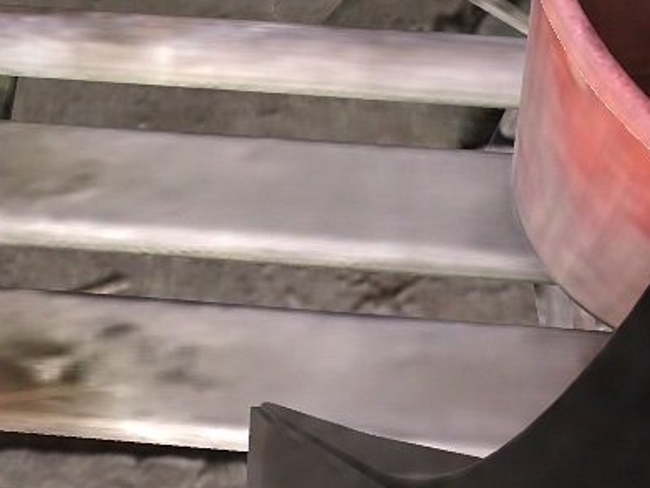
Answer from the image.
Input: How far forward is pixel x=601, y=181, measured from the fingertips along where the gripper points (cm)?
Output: 29 cm
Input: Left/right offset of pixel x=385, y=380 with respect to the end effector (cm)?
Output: right by 12 cm
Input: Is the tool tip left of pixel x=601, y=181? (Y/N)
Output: Y
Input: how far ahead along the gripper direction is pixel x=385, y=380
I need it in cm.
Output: 30 cm
